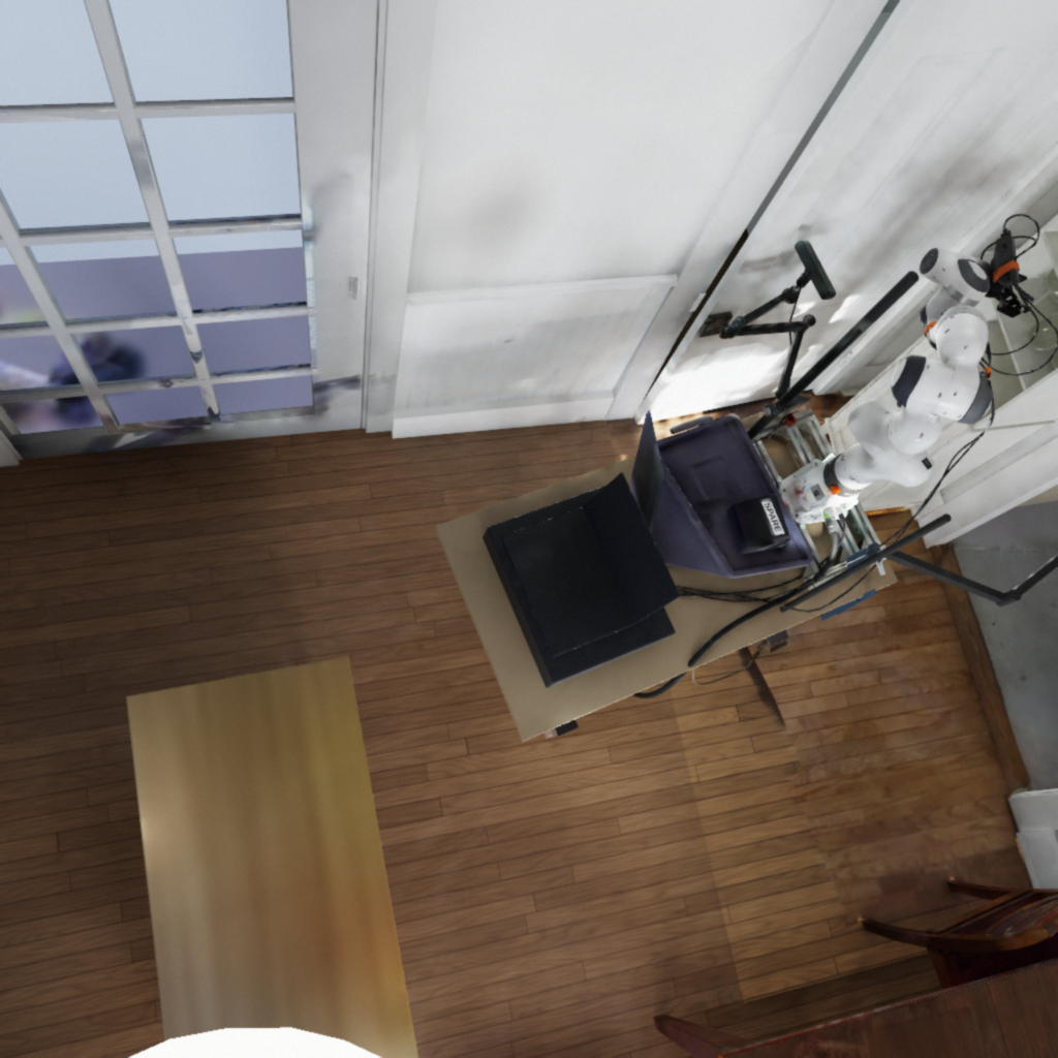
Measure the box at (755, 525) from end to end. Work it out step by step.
True size: about 13.7 cm
Edges: (733, 532), (784, 517)
Size in pixels = sqrt((784 - 733)^2 + (532 - 517)^2) = 53 px
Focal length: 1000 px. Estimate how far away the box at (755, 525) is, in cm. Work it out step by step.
Depth = focal length * true size / size in pixels = 1000 * 13.7 / 53 = 258.5 cm
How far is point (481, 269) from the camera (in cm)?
270.1
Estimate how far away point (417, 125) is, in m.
2.094
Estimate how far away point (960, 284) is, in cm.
245.8
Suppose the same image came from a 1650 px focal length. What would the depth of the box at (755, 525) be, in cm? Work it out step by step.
Depth = focal length * true size / size in pixels = 1650 * 13.7 / 53 = 426.5 cm
